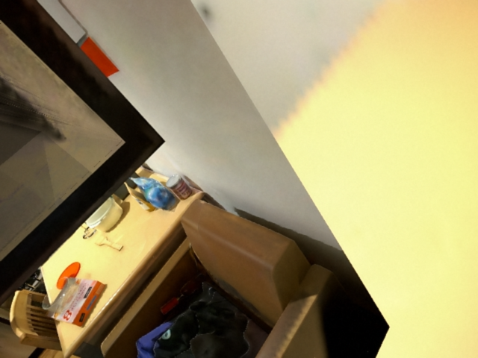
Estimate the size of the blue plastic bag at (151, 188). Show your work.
Physical size ≈ 23.8 cm
Edge pixels: (140, 177), (170, 208)
Size in pixels = √((170 − 140)² + (208 − 177)²) = 43 px
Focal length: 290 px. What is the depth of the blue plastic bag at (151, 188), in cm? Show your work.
Distance = focal length × physical size / size in pixels = 290 × 23.8 / 43 = 160.5 cm
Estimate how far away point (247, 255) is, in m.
0.952
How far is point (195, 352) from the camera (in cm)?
109.0
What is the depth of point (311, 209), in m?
0.828
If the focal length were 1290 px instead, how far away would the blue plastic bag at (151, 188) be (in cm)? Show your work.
Distance = focal length × physical size / size in pixels = 1290 × 23.8 / 43 = 714.0 cm
